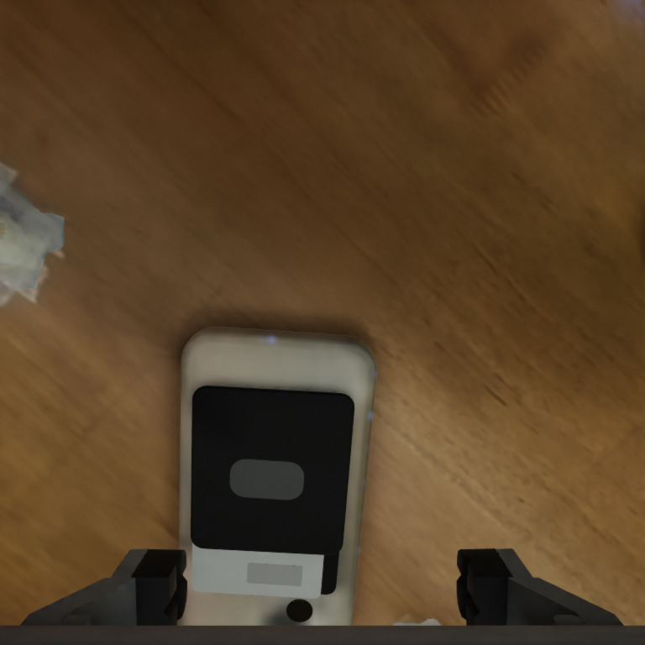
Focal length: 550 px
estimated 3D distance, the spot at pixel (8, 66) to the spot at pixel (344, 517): 20 cm
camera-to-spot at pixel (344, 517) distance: 21 cm
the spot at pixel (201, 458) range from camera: 21 cm
